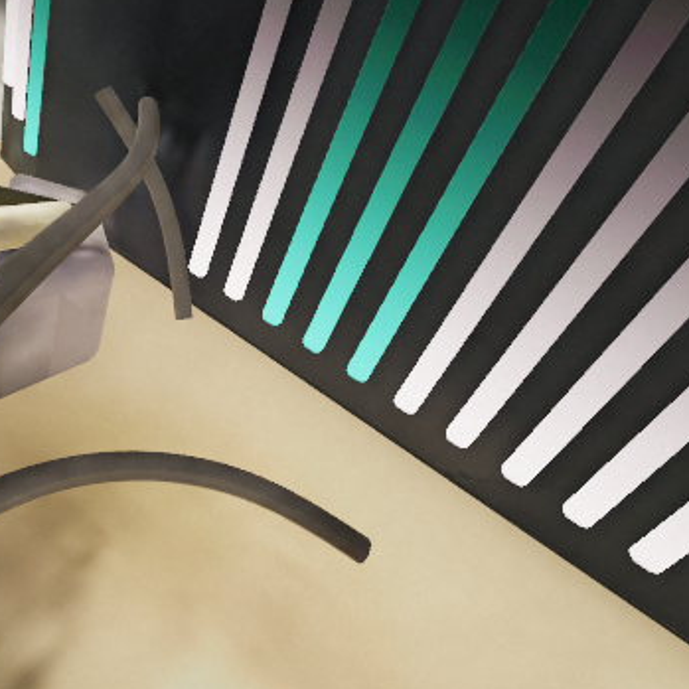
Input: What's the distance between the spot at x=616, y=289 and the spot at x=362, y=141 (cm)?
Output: Approximately 8 centimetres.
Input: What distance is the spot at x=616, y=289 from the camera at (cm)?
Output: Approximately 11 centimetres.
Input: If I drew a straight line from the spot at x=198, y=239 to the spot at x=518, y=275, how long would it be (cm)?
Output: Approximately 11 centimetres.
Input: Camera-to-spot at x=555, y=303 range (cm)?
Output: Approximately 12 centimetres.
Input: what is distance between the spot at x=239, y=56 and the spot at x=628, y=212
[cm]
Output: Approximately 12 centimetres.
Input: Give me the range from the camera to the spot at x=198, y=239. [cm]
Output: Approximately 15 centimetres.
